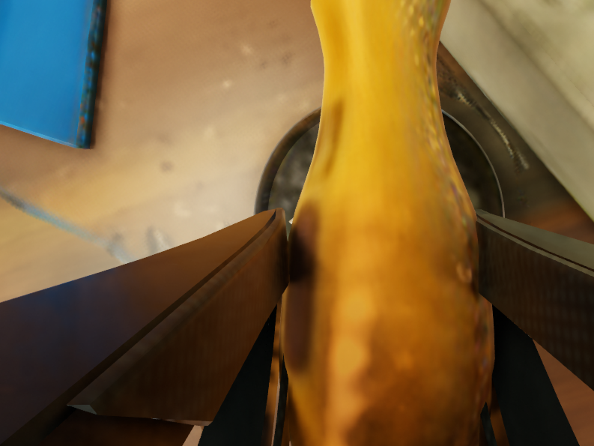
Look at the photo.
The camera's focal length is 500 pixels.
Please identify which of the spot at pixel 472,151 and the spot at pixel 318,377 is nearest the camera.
spot at pixel 318,377
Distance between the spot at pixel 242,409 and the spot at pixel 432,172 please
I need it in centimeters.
3.8
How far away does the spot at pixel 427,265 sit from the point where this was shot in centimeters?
6.0
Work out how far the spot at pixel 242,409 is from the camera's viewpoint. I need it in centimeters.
6.4
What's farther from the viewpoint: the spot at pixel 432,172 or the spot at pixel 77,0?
spot at pixel 77,0
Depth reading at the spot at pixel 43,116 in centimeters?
15.0
